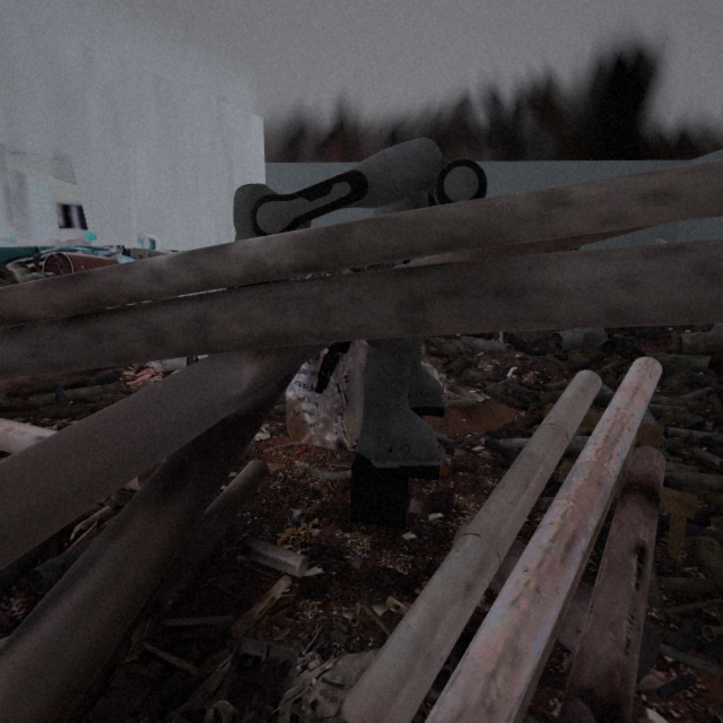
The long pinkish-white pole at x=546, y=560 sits 655 mm from the camera.
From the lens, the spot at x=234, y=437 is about 944 mm away.
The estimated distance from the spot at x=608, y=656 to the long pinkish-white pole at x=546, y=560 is 127 mm.
